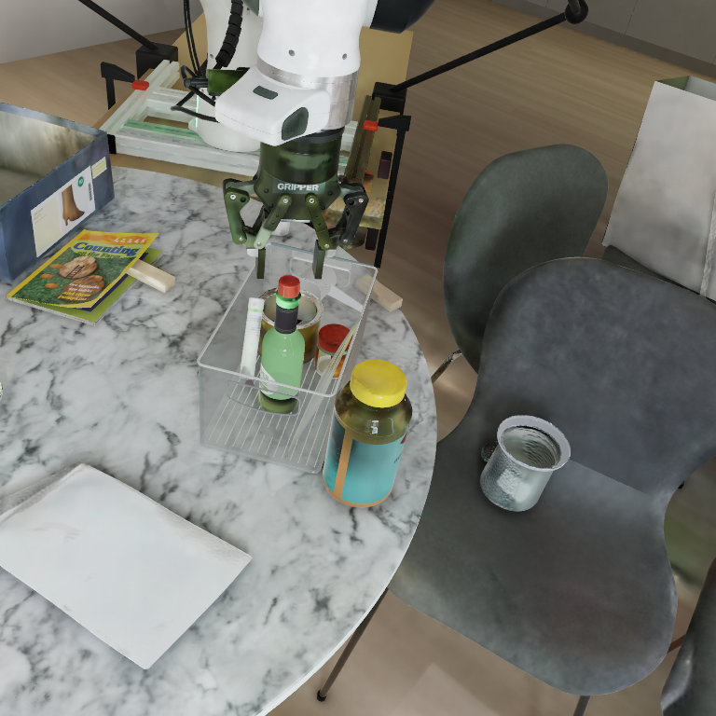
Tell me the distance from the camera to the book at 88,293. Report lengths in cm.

About 98.4cm.

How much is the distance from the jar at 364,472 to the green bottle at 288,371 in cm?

About 15.7cm.

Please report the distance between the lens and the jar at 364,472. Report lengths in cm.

About 75.9cm.

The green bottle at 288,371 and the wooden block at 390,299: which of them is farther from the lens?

The wooden block.

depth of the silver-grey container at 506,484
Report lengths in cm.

About 117.2cm.

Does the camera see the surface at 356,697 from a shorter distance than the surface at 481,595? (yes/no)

No.

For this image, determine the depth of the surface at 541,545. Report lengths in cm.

About 116.9cm.

